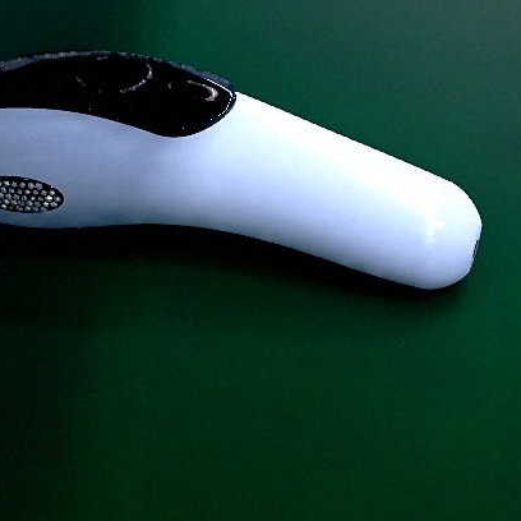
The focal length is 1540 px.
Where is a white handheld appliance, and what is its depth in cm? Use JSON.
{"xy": [47, 111], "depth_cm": 51.6}
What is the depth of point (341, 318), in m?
0.503
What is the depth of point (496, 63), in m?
0.648
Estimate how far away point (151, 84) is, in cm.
51.9
